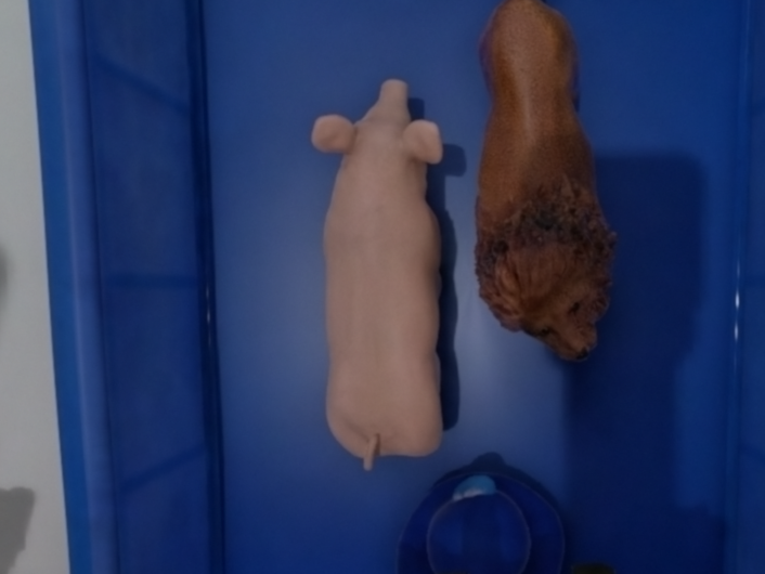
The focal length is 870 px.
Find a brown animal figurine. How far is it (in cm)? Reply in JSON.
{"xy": [535, 290], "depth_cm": 18.3}
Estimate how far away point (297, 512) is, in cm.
26.3
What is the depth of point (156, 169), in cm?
21.8
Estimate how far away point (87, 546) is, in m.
0.191
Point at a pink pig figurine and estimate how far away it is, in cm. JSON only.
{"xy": [402, 269], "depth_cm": 20.8}
